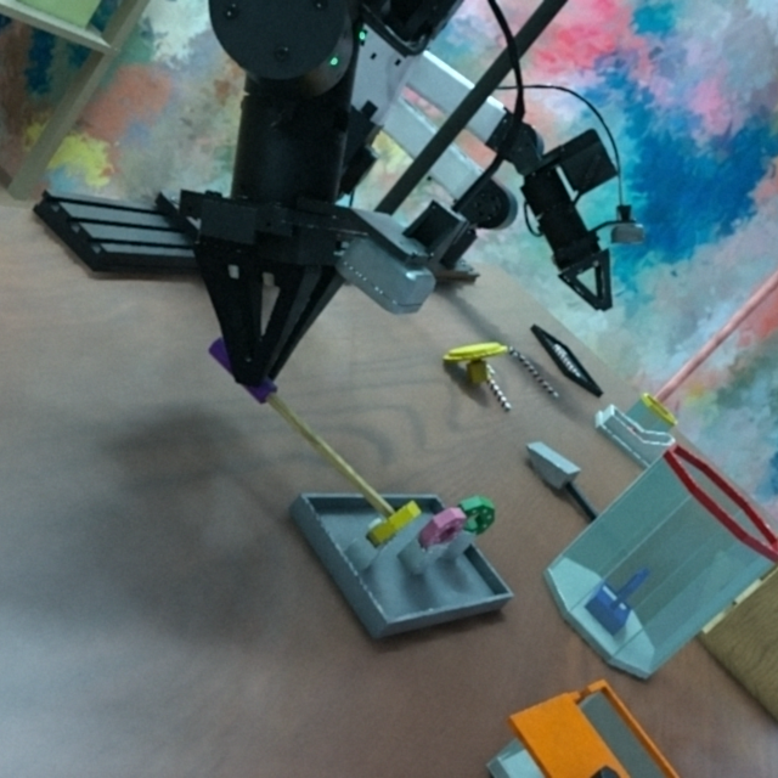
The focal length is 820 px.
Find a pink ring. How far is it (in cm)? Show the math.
Location: (455, 519)
Edge pixels: (423, 548), (460, 510)
Size in pixels = √((460 - 423)² + (548 - 510)²) = 53 px
True size ≈ 3.1 cm
Distance = focal length × true size / size in pixels = 820 × 3.1 / 53 = 48.0 cm
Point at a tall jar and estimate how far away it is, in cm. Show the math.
Location: (640, 570)
Edge pixels: (605, 510), (713, 618)
Size in pixels = √((713 - 605)² + (618 - 510)²) = 153 px
True size ≈ 10.7 cm
Distance = focal length × true size / size in pixels = 820 × 10.7 / 153 = 57.3 cm
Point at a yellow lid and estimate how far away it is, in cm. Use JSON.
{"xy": [475, 372], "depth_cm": 89.2}
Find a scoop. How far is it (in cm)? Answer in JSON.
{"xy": [558, 475], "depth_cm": 80.8}
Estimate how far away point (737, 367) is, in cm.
178.0
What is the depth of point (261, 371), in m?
0.46
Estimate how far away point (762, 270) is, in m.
1.74
